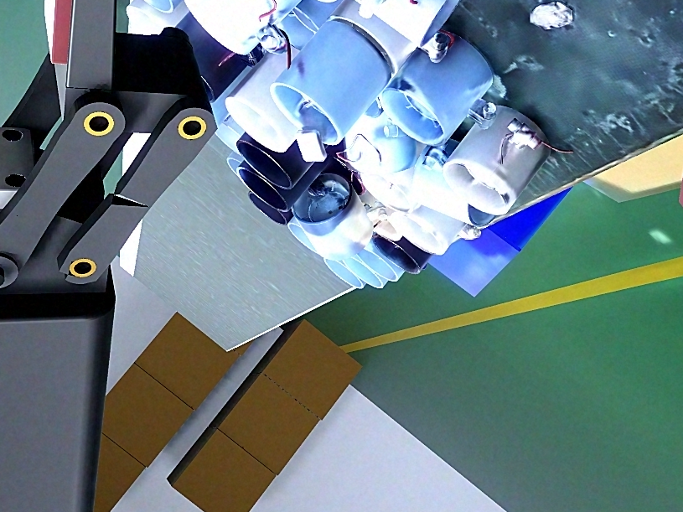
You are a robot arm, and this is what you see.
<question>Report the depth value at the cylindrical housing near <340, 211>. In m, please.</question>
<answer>Roughly 0.793 m</answer>
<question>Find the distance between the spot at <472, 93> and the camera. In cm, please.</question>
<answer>Roughly 63.0 cm</answer>
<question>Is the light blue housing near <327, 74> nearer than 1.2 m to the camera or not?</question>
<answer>Yes</answer>
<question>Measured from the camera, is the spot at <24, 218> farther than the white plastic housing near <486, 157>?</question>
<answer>No</answer>
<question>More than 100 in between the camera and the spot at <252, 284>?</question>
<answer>No</answer>
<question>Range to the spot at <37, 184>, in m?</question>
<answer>Roughly 0.205 m</answer>
